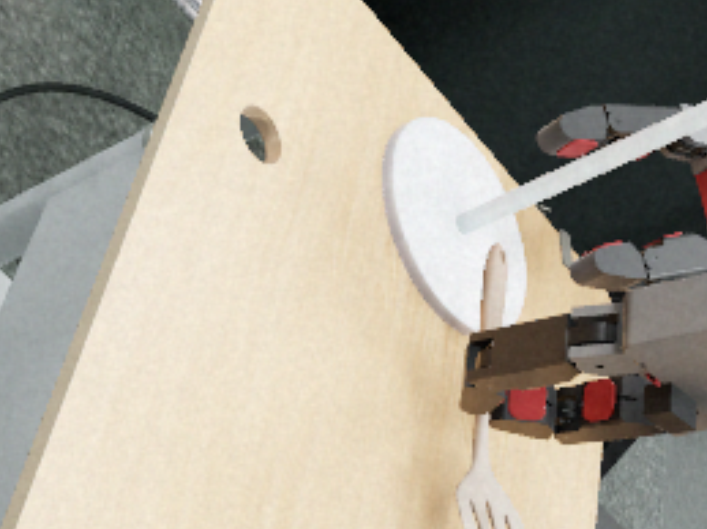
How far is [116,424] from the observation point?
0.99m

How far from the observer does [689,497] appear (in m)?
3.13

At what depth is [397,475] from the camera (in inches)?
48.41

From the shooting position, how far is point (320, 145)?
1296 millimetres

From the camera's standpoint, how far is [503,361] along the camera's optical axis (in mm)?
1182

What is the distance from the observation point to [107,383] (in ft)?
3.28

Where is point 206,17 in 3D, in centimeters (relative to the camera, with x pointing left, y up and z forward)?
(11.6, 19.4, 122.7)

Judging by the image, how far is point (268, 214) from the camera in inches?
47.44

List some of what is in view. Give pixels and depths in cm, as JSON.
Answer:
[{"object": "white utensil stand", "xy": [424, 216], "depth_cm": 137.3}, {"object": "beige slotted spatula", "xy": [476, 503], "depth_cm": 121.3}]

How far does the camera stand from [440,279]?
1.36 metres

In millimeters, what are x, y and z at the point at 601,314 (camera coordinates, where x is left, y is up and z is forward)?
(-180, -37, 1144)

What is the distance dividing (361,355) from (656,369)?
237 millimetres
